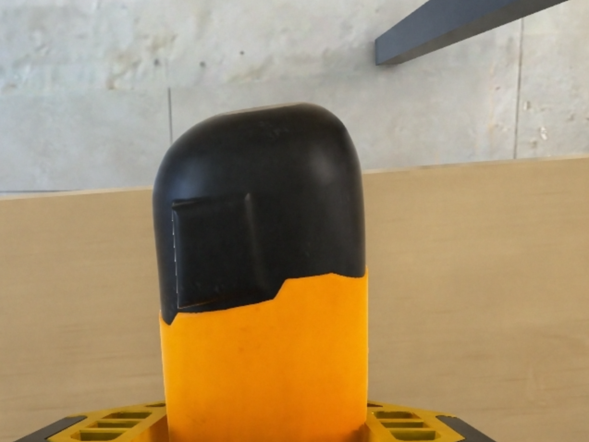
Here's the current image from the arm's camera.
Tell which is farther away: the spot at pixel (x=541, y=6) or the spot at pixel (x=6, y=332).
The spot at pixel (x=541, y=6)
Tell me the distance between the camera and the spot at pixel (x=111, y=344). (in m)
0.285 meters
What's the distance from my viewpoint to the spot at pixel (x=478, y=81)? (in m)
1.016 meters
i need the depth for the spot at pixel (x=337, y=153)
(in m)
0.124 meters
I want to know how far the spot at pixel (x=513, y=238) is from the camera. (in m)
0.281 meters
